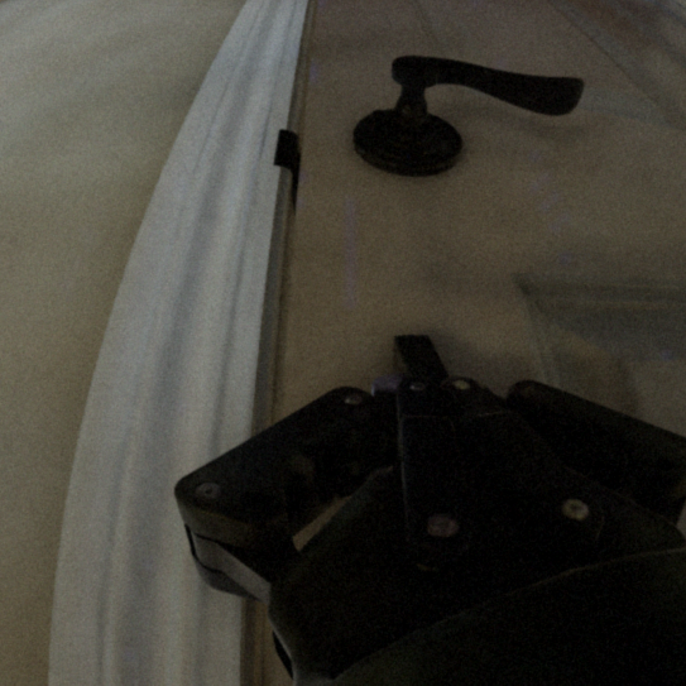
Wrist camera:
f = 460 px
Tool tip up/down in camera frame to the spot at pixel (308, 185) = up
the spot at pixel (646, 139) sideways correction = right 21.5 centimeters
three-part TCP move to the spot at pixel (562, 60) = right 19.5 centimeters, up 18.1 centimeters and forward 25.9 centimeters
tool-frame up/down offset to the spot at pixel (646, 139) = up 10.6 centimeters
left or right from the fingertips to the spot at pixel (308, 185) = left
